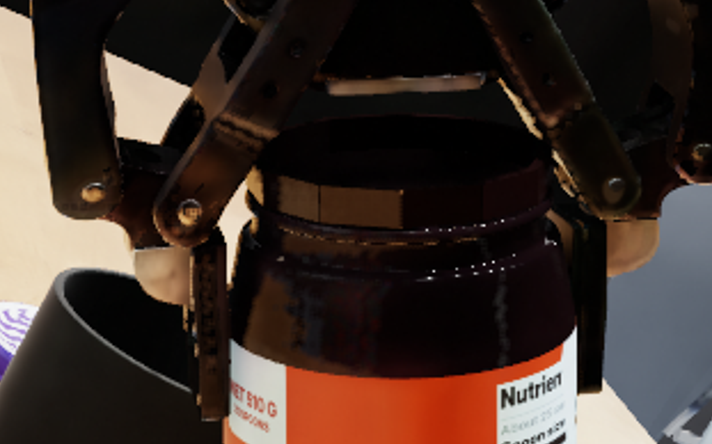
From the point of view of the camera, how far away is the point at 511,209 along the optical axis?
435mm

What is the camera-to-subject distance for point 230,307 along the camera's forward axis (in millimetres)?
454

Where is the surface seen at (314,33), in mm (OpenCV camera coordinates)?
(-8, -35, 428)

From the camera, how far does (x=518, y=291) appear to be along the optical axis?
43.6 centimetres

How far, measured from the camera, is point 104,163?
0.433 meters

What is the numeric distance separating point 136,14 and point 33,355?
2.380ft

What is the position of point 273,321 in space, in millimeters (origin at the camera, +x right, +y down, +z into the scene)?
(-16, 19, 438)

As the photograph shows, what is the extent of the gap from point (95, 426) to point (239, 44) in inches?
5.85

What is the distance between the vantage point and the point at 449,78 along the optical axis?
1.455ft

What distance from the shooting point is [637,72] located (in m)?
1.419

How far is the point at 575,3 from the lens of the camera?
1372 mm

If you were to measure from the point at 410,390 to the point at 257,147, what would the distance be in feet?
0.179

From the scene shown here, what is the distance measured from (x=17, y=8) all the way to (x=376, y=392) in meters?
0.882

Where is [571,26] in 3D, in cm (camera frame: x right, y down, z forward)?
(13.0, -11.8, 137.8)

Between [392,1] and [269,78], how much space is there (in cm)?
2.9

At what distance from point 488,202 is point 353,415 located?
4.7cm

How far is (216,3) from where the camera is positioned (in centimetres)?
129.9

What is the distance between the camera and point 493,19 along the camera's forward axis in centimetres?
43.3
